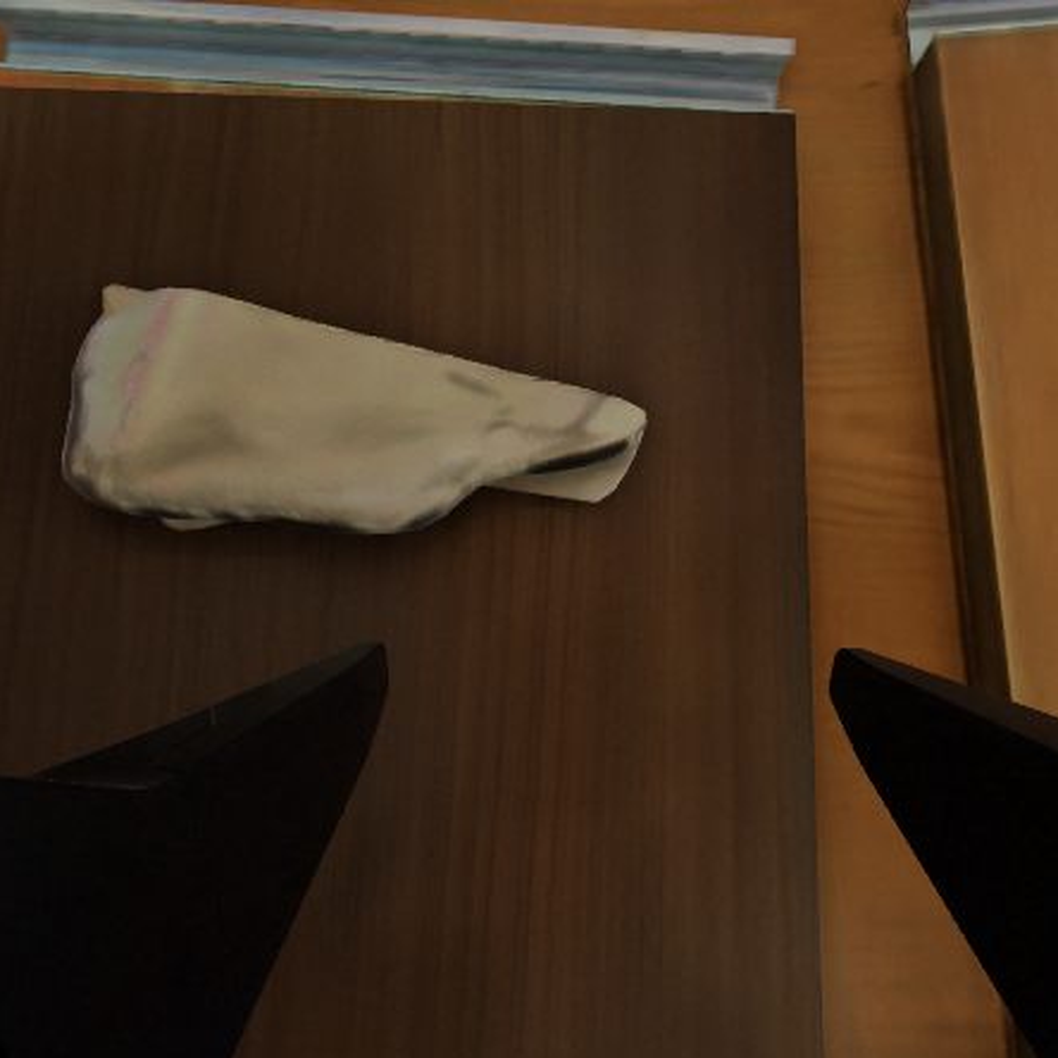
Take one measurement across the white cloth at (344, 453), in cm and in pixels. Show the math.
Real size ≈ 7.2 cm
Edges: (325, 531), (375, 336)
Size in pixels = √((375 - 325)² + (531 - 336)²) = 201 px
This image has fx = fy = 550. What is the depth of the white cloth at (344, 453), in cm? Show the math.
Depth = focal length · real size / size in pixels = 550 · 7.2 / 201 = 19.7 cm
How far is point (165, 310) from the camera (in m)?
0.19
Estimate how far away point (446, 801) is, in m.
0.20
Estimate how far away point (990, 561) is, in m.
0.21
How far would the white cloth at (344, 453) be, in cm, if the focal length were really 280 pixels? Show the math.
Depth = focal length · real size / size in pixels = 280 · 7.2 / 201 = 10.0 cm
